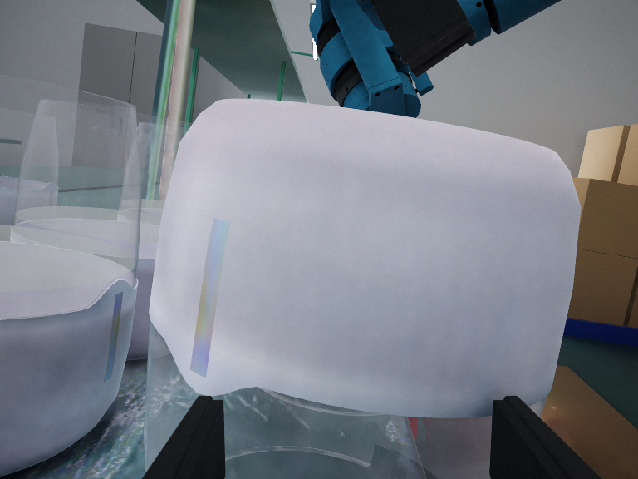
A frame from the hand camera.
sensor-to-pixel <257, 115> distance (cm):
15.4
estimated depth of pixel <429, 165> (cm):
13.9
pixel <304, 288> depth estimate (cm):
14.1
depth difference (pixel <79, 332> farther than pixel <213, 169>) (cm):
8.3
depth reading for pixel <453, 369> (cm):
14.4
